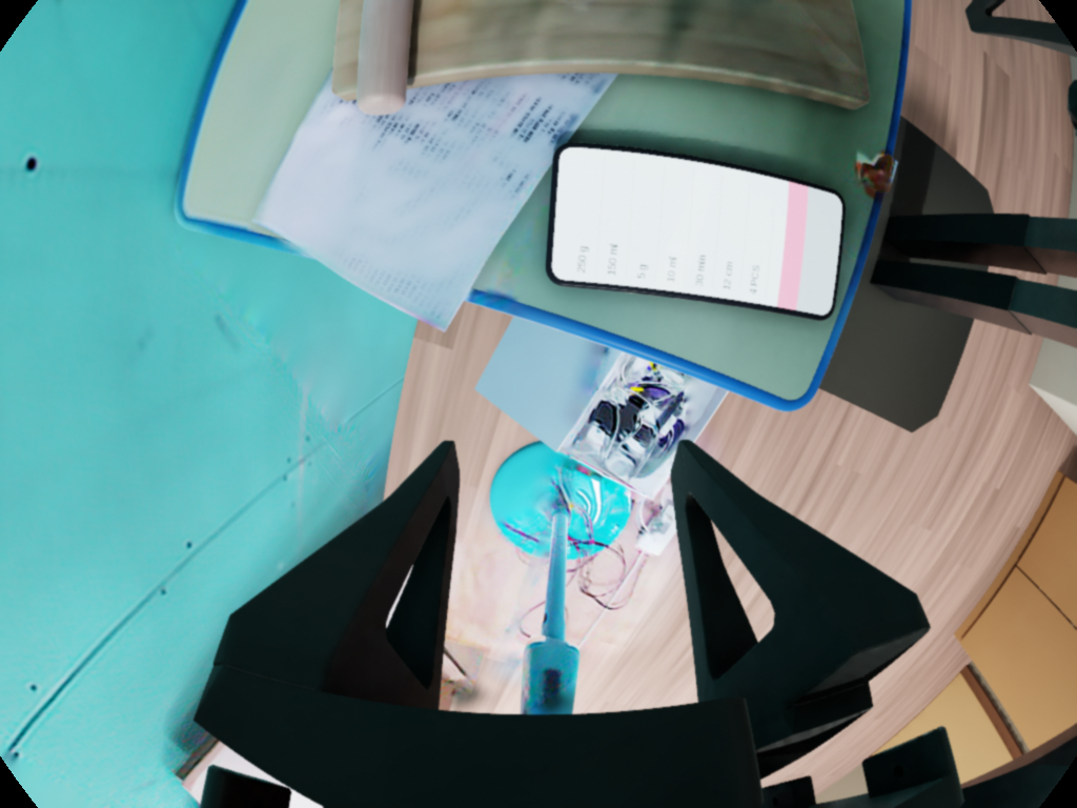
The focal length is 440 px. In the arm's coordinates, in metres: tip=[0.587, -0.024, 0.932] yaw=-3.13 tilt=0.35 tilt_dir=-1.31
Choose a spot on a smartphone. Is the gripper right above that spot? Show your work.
Smartphone: at (621, 218)
Spot straight below the gripper: (578, 284)
Error right in the picture ≈ 0.023 m
Error up in the picture ≈ 0.075 m
Picture right, in the arm's axes = (cos(yaw), sin(yaw)) = (cos(-3.13), sin(-3.13)) = (-1.000, -0.012)
Picture up, in the arm's axes = (-sin(yaw), cos(yaw)) = (0.012, -1.000)
Move = error right × picture right + error up × picture up = 0.023 × (-1.000, -0.012) + 0.075 × (0.012, -1.000) = (-0.022, -0.075) m
Goal = tip + move = (0.587, -0.024) + (-0.022, -0.075) = (0.565, -0.099) m
Distance to move = √((-0.022)² + (-0.075)²) = 0.078 m
Lined up (within 0.02 m)? 0.078 ≥ 0.02, so no
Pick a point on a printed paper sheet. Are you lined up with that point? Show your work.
Printed paper sheet: at (417, 243)
Spot straight below the gripper: (578, 284)
Error right in the picture ≈ -0.085 m
Error up in the picture ≈ 0.064 m
Picture right, in the arm's axes = (cos(yaw), sin(yaw)) = (cos(-3.13), sin(-3.13)) = (-1.000, -0.012)
Picture up, in the arm's axes = (-sin(yaw), cos(yaw)) = (0.012, -1.000)
Move = error right × picture right + error up × picture up = -0.085 × (-1.000, -0.012) + 0.064 × (0.012, -1.000) = (0.086, -0.063) m
Goal = tip + move = (0.587, -0.024) + (0.086, -0.063) = (0.673, -0.087) m
Distance to move = √(0.086² + (-0.063)²) = 0.107 m
Lined up (within 0.02 m)? 0.107 ≥ 0.02, so no
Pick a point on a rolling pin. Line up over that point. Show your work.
Rolling pin: at (387, 53)
Spot straight below the gripper: (578, 284)
Error right in the picture ≈ -0.086 m
Error up in the picture ≈ 0.160 m
Picture right, in the arm's axes = (cos(yaw), sin(yaw)) = (cos(-3.13), sin(-3.13)) = (-1.000, -0.012)
Picture up, in the arm's axes = (-sin(yaw), cos(yaw)) = (0.012, -1.000)
Move = error right × picture right + error up × picture up = -0.086 × (-1.000, -0.012) + 0.160 × (0.012, -1.000) = (0.088, -0.159) m
Goal = tip + move = (0.587, -0.024) + (0.088, -0.159) = (0.675, -0.183) m
Distance to move = √(0.088² + (-0.159)²) = 0.182 m
Already lined up (within 0.02 m)? 0.182 ≥ 0.02, so no
